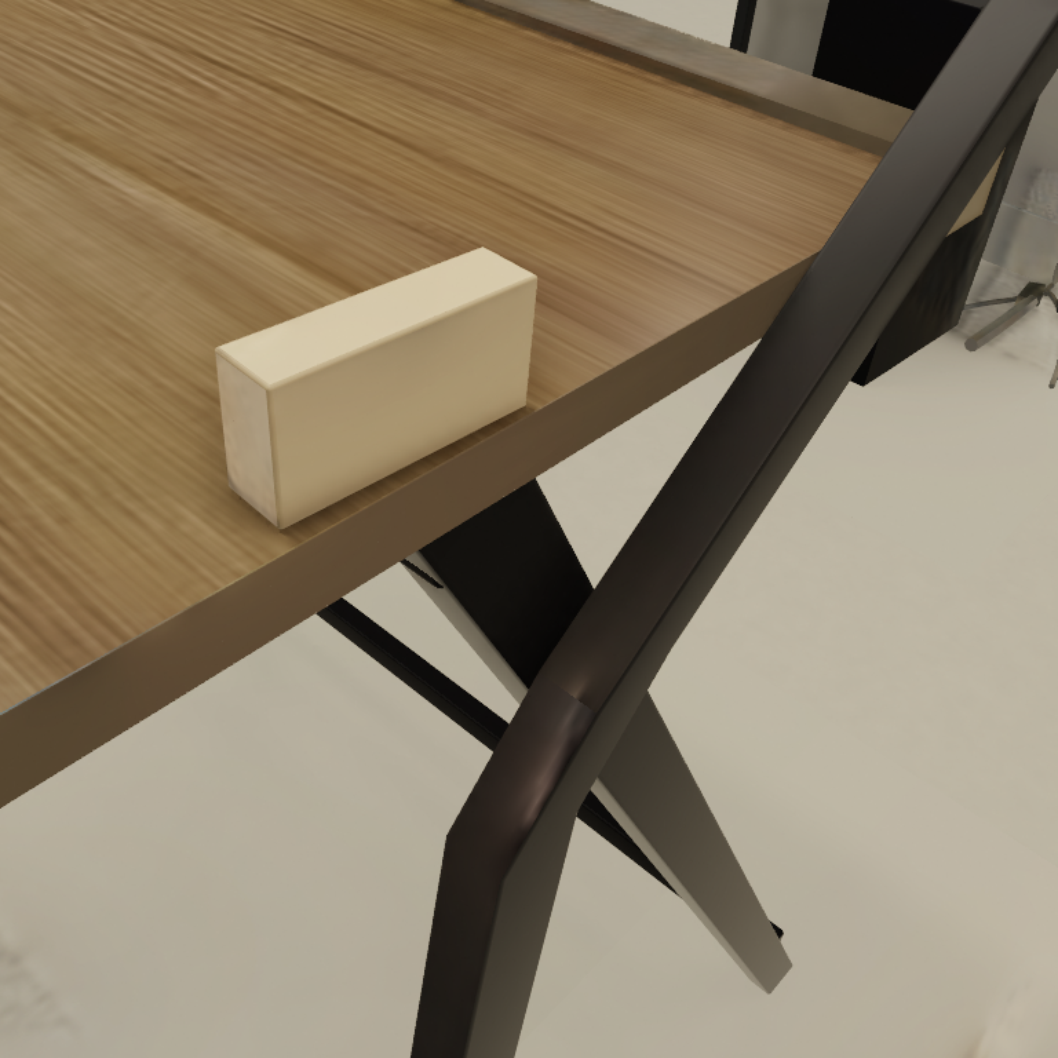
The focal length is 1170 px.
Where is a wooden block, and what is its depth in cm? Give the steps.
Position in the image: (397, 374)
Opposite edges: (224, 447), (533, 331)
Size in the image = sqrt((533 - 224)**2 + (447 - 331)**2) = 330 px
Actual size ~ 6.2 cm
Depth = focal length * actual size / size in the image = 1170 * 6.2 / 330 = 22.0 cm
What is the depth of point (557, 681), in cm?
29.0
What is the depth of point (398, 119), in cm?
34.5
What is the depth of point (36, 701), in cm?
16.9
